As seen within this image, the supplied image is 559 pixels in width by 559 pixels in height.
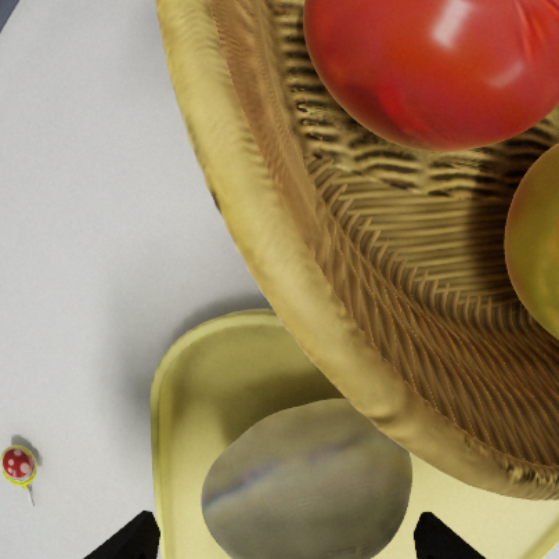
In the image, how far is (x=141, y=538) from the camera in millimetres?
80

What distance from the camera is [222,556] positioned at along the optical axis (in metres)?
0.172

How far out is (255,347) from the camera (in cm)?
13.1

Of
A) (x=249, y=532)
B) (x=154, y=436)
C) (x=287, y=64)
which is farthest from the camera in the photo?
(x=154, y=436)

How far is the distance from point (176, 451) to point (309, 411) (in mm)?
81

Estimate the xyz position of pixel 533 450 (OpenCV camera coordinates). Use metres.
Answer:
(0.059, 0.039, 0.058)

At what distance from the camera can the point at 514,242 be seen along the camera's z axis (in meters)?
0.084

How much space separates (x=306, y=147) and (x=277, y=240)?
0.249ft

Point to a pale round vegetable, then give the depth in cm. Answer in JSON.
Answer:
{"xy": [303, 497], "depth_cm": 7.6}

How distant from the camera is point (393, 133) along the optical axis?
0.239ft

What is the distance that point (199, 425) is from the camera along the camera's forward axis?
14.2cm

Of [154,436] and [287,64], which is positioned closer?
[287,64]

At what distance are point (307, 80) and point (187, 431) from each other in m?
0.148

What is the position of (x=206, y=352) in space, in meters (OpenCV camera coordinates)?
(-0.029, 0.028, 0.132)

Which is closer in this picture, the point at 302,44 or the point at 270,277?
the point at 270,277

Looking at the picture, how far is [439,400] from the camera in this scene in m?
0.057

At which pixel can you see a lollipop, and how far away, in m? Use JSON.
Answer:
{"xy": [24, 462], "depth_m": 0.146}

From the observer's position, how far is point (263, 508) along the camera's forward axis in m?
0.077

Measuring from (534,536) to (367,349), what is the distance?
1.019 ft
